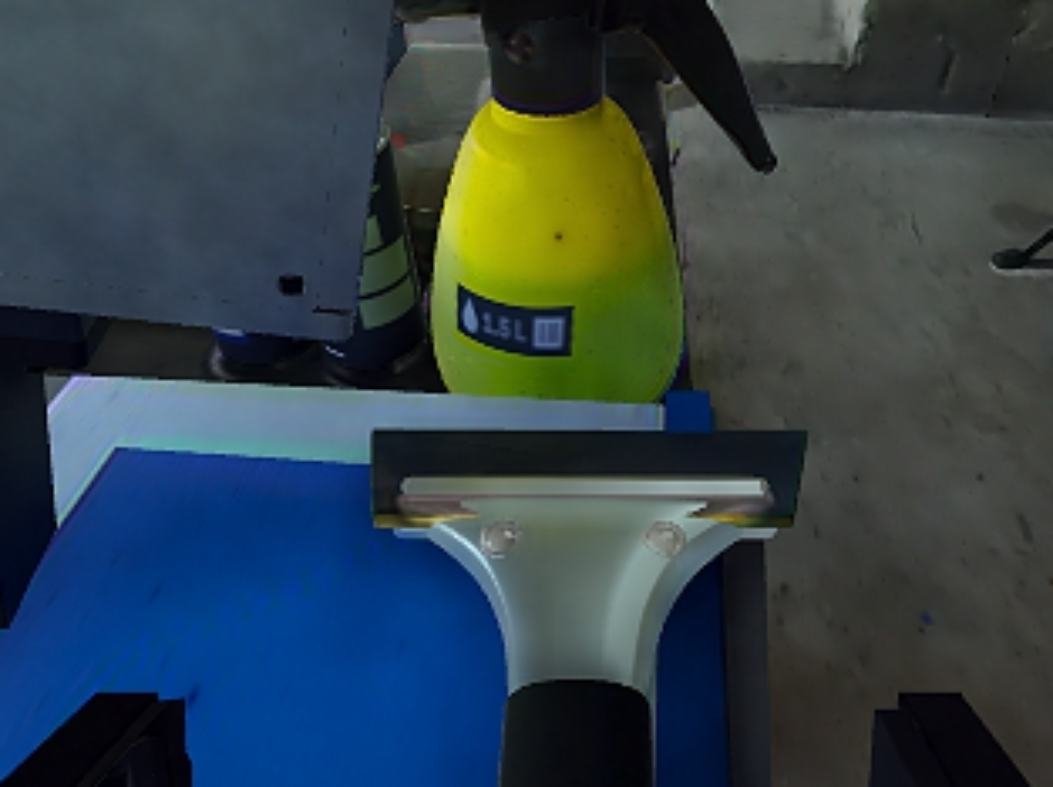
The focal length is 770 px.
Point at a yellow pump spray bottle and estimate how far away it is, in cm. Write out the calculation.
Position in the image: (553, 297)
Edge pixels: (437, 250), (676, 250)
Apparent size = 676 - 437 = 239 px
Actual size ≈ 11.9 cm
Distance = focal length · actual size / apparent size = 770 · 11.9 / 239 = 38.3 cm
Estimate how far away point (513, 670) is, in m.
0.141
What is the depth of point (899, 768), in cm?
7.3
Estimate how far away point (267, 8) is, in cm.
9.9
